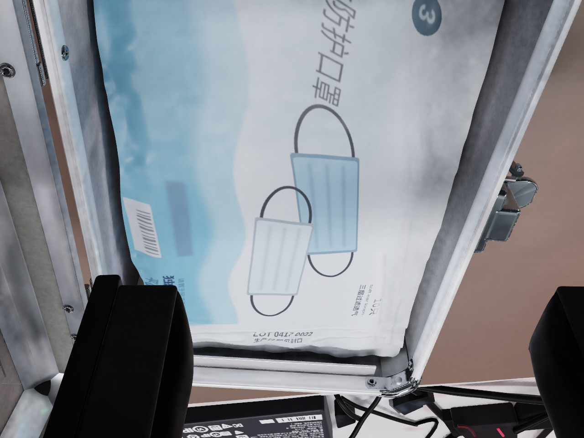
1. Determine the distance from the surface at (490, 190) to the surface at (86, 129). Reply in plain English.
Straight line: 0.153 meters.
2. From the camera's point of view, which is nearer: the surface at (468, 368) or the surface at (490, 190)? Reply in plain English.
The surface at (490, 190) is nearer.
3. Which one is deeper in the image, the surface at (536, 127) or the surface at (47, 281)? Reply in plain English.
The surface at (536, 127), by depth.
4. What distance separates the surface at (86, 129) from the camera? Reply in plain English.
About 0.216 meters.
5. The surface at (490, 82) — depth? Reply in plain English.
About 0.223 meters.
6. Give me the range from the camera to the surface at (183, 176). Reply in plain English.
I'd estimate 0.238 meters.
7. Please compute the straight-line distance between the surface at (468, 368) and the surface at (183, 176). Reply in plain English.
Straight line: 0.354 meters.
